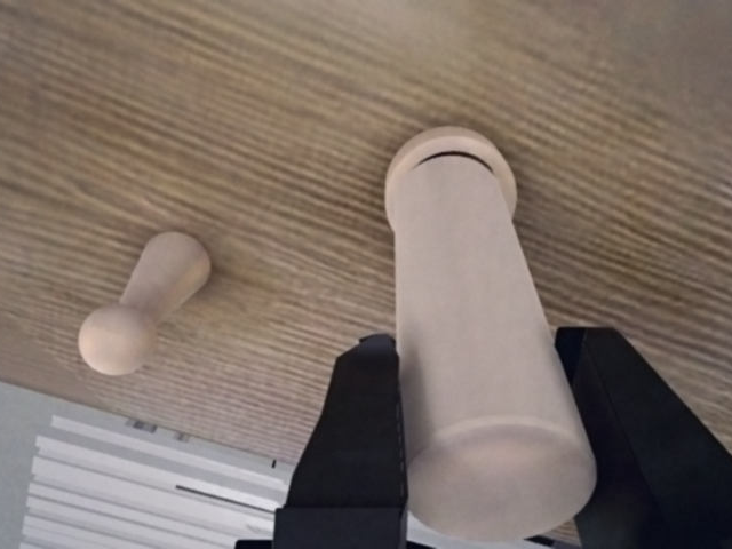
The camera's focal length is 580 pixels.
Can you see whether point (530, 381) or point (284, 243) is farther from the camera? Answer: point (284, 243)
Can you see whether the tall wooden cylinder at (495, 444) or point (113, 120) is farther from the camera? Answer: point (113, 120)
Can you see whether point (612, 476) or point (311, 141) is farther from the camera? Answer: point (311, 141)
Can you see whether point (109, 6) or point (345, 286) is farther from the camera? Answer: point (345, 286)
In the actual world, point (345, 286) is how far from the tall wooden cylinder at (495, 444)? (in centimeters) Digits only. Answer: 13.6
